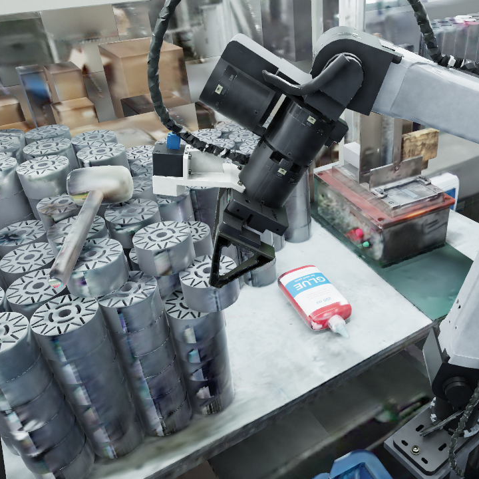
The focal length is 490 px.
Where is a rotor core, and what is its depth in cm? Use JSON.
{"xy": [173, 237], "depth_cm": 63.4}
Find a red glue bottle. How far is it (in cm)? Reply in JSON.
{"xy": [297, 283], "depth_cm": 94.7}
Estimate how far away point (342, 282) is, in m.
1.016
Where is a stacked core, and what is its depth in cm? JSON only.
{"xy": [70, 369], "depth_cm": 57.4}
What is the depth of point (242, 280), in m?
1.035
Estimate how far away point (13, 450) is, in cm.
67.8
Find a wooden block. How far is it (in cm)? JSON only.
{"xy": [414, 144], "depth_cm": 103.5}
